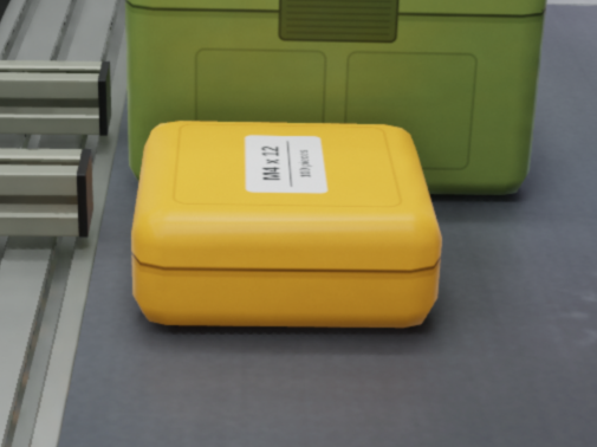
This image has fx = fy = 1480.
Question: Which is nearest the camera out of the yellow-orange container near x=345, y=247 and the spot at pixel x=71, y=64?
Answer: The yellow-orange container near x=345, y=247 is closer to the camera.

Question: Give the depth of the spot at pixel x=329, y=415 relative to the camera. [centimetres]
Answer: The camera is 52.5 cm from the spot at pixel x=329, y=415.

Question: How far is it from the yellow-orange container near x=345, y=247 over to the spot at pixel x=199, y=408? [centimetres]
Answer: Around 8.4 cm.

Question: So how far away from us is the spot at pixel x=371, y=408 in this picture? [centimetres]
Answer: Maybe 53.1 cm.

